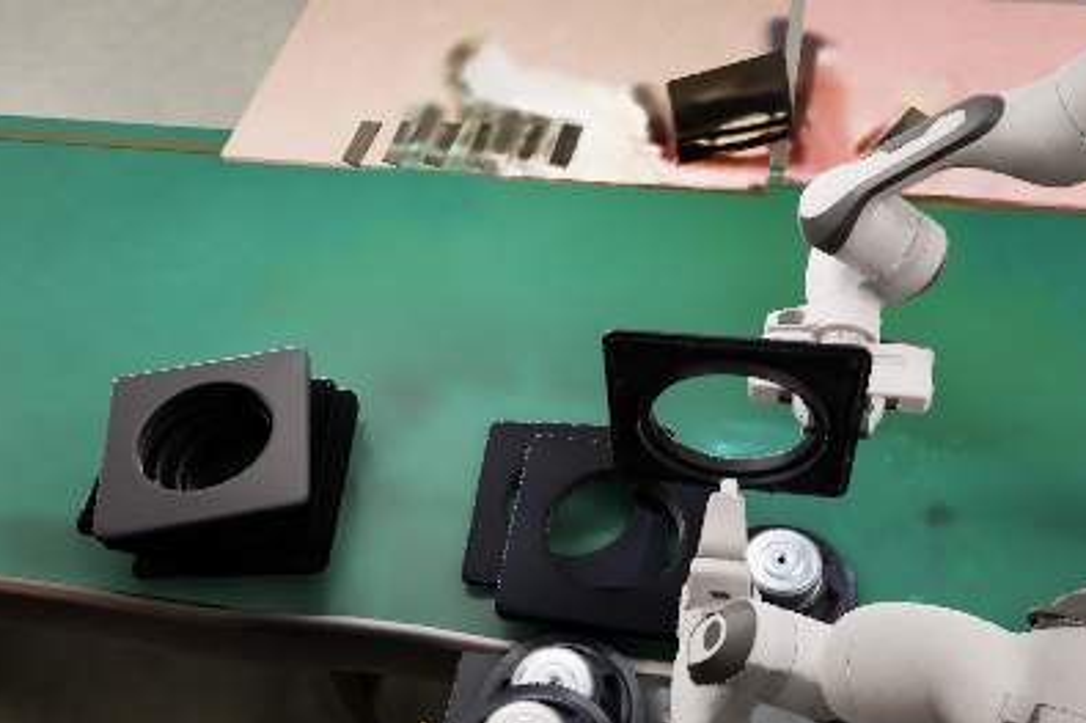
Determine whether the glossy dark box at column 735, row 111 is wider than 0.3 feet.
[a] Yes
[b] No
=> a
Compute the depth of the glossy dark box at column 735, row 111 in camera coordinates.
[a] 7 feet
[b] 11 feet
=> a
